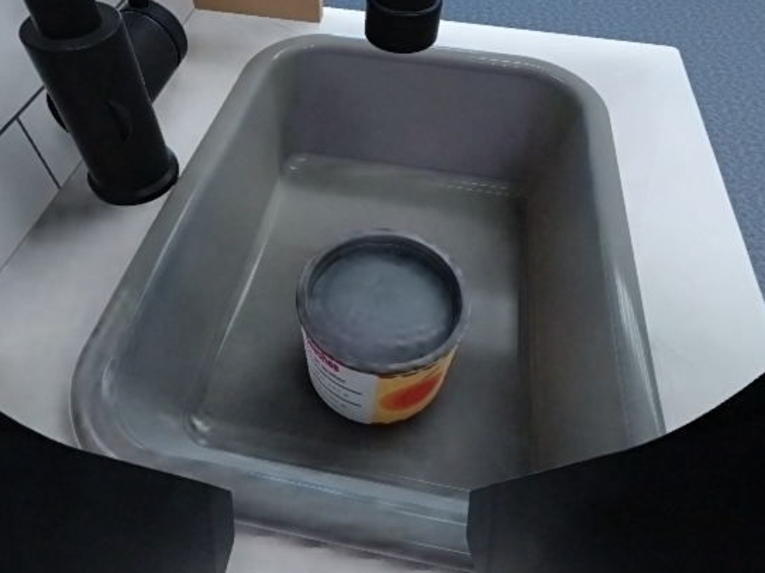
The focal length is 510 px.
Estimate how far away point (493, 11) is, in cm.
154.5
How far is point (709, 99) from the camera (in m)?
1.302
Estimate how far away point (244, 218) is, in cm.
25.2
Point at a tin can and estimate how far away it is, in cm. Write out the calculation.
Position in the image: (413, 393)
Edge pixels: (309, 372), (439, 387)
Span in pixels = √((439 − 309)² + (387 − 372)²) = 131 px
Actual span ≈ 5.3 cm
Distance from the camera = focal length × actual span ÷ span in pixels = 510 × 5.3 ÷ 131 = 20.6 cm
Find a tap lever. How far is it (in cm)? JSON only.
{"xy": [148, 10], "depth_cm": 19.4}
